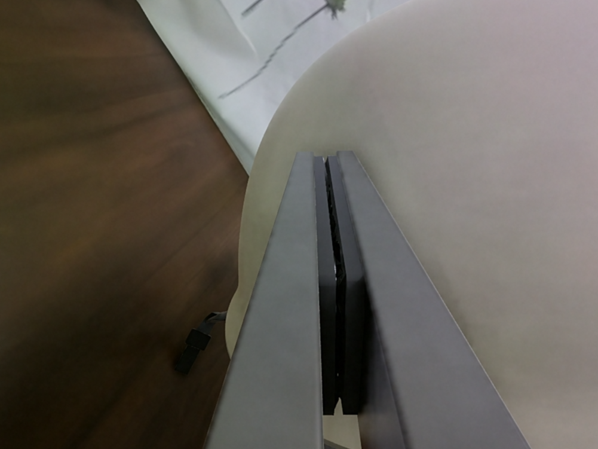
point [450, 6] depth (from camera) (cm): 11
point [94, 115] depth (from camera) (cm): 41
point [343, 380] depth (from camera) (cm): 5
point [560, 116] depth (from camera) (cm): 8
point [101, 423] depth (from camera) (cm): 30
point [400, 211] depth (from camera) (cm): 9
